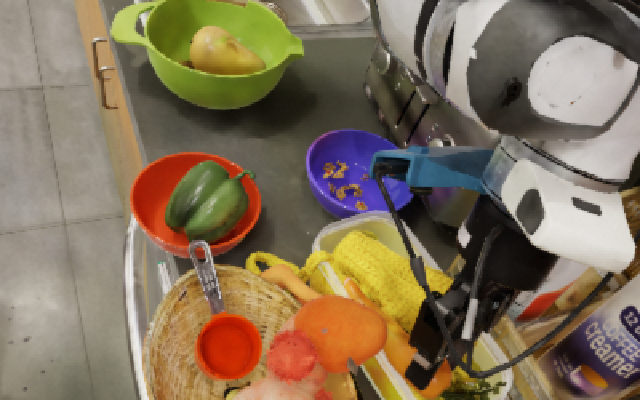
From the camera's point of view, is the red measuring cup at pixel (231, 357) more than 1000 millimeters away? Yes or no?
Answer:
No.
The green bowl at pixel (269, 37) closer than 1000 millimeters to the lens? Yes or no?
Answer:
Yes.
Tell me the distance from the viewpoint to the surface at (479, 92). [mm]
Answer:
~322 millimeters.
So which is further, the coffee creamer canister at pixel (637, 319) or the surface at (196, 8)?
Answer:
The surface at (196, 8).
